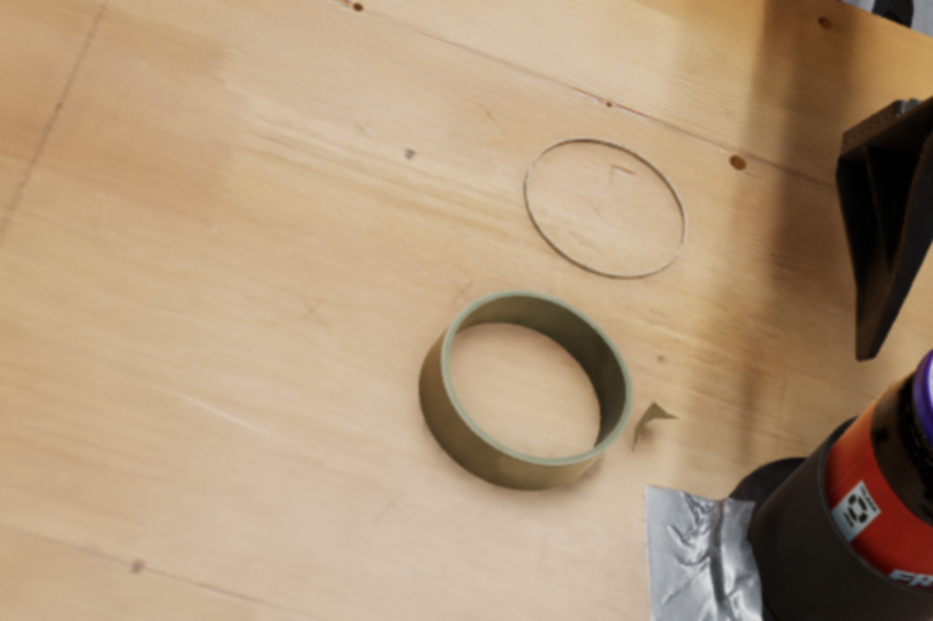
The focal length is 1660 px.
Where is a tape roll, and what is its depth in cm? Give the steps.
Position in the image: (432, 385)
Endpoints: (452, 319), (594, 461)
Apparent size = sqrt((594 - 452)^2 + (461 - 319)^2) = 201 px
Actual size: about 8.1 cm
Distance from the camera = focal length * actual size / apparent size = 1660 * 8.1 / 201 = 66.9 cm
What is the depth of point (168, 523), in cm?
59.2
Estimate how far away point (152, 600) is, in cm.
57.3
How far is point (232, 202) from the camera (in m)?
0.68
